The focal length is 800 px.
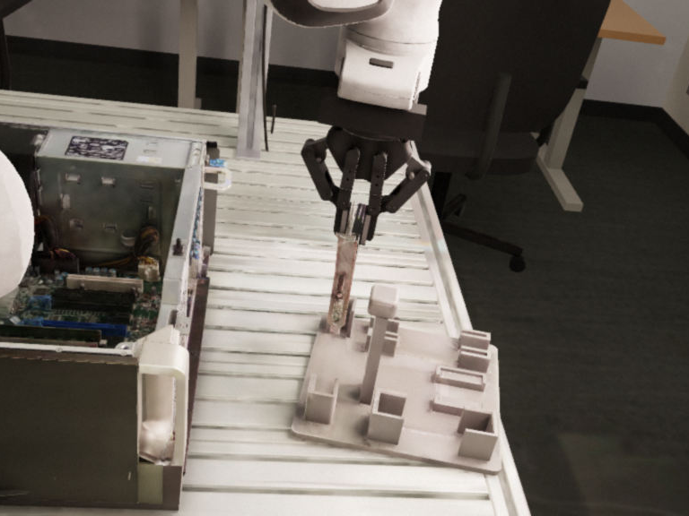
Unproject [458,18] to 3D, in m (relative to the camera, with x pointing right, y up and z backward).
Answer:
(0.285, 0.598, -1.998)

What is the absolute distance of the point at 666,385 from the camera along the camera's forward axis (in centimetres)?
230.8

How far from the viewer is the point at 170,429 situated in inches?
28.96

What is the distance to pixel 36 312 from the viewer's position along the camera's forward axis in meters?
0.902

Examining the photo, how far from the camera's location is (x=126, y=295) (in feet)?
3.058

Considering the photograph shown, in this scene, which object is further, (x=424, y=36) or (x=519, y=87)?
(x=519, y=87)

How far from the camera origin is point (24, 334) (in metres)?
0.835

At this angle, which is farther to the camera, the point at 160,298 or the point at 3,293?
the point at 160,298

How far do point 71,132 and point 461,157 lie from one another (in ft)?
4.880

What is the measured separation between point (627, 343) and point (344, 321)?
6.231ft

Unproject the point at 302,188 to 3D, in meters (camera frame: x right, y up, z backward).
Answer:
(-0.066, 0.110, -1.276)

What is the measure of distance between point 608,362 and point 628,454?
371mm

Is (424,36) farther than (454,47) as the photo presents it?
No

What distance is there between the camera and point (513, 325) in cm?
245.2

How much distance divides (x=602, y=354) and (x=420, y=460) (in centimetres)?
172.1

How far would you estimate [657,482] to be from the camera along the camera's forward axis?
198.5 centimetres

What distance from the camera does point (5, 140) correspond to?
3.003 feet
